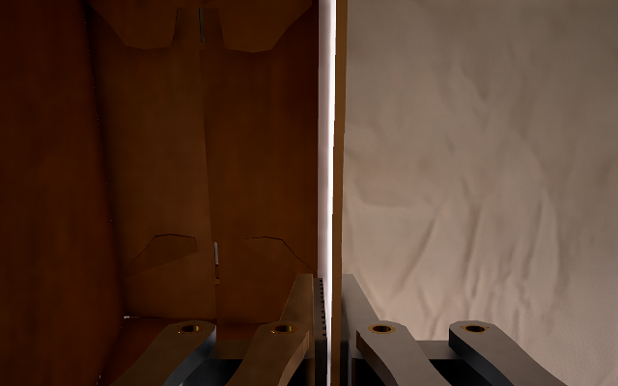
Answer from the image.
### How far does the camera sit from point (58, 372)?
The camera depth at point (58, 372) is 255 mm.

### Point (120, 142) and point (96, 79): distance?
As the crow flies, point (120, 142) to point (96, 79) is 30 mm.

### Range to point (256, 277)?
The z-distance from the camera to point (256, 277) is 334 mm.

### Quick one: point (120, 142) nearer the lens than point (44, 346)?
Nope.

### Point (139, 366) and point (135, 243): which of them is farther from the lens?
From the camera's viewpoint, the farther of point (139, 366) and point (135, 243) is point (135, 243).

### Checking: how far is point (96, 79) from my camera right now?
From where the picture was taken, point (96, 79) is about 296 mm away.

